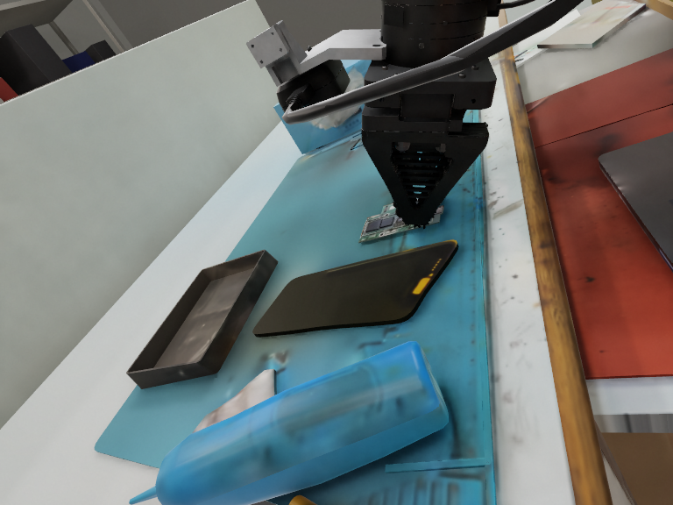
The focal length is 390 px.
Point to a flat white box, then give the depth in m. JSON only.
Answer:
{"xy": [592, 34], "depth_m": 0.516}

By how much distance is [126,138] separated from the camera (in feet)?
1.847

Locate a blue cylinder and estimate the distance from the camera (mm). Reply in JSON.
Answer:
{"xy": [223, 470], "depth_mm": 161}

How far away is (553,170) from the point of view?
34.2cm

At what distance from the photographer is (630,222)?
0.259 m

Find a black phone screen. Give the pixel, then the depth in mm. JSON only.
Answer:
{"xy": [304, 297], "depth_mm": 285}

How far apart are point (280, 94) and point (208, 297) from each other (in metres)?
0.205

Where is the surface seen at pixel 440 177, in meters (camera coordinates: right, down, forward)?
(0.063, -0.045, 0.236)

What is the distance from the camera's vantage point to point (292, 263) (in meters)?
0.344

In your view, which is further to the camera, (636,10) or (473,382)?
(636,10)

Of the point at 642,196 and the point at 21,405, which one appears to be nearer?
the point at 642,196

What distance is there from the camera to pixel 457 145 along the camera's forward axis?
0.684 ft

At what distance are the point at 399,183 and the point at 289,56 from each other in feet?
0.320

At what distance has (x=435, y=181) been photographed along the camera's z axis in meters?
0.243

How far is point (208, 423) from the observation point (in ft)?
0.750

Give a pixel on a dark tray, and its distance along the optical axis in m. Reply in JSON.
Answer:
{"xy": [223, 294], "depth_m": 0.360}

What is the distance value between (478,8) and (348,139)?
350 mm

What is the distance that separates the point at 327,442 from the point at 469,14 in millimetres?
208

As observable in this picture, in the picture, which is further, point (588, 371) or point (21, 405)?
point (21, 405)

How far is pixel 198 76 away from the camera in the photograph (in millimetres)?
714

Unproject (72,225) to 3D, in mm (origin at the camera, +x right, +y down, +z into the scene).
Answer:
(-320, -32, 476)
